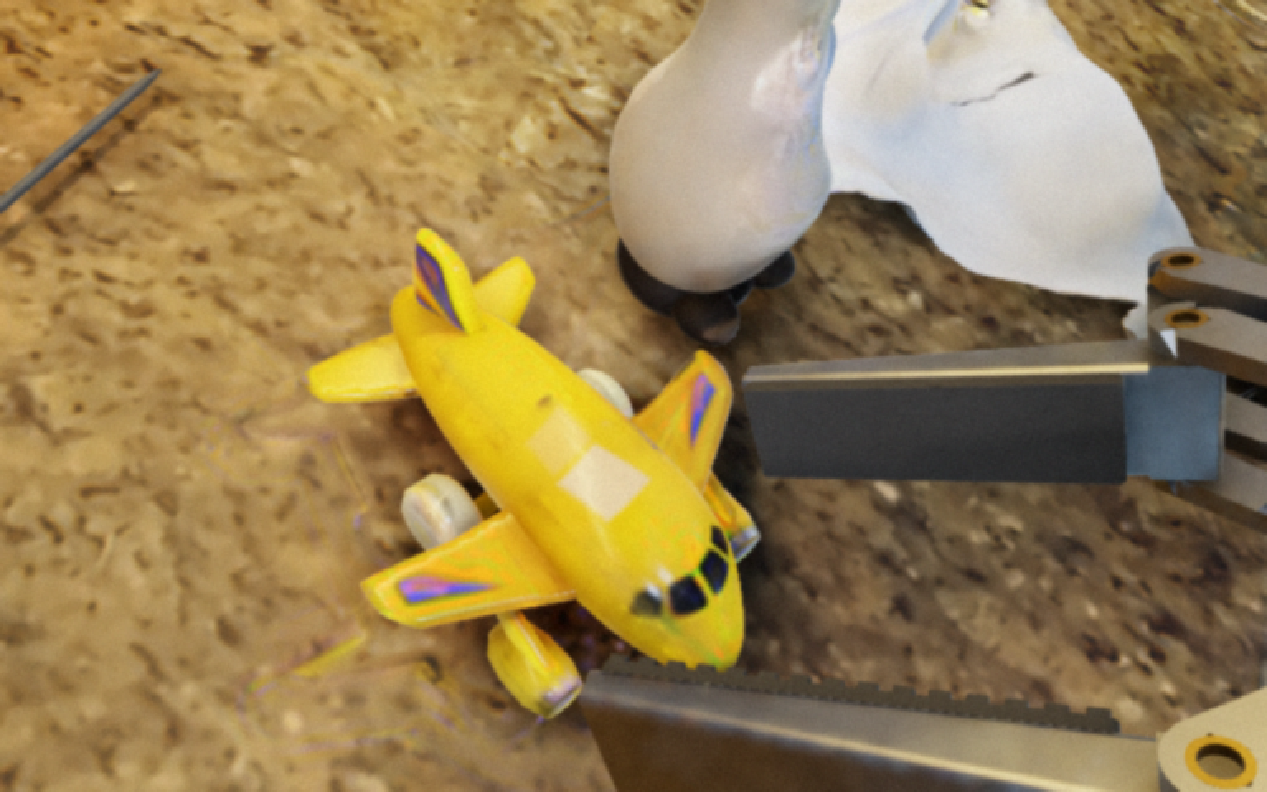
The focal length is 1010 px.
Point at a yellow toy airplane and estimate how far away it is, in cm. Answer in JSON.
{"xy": [659, 565], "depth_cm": 22.5}
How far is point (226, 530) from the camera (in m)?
0.264
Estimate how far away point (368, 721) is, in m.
0.250
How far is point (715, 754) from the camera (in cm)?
12.6
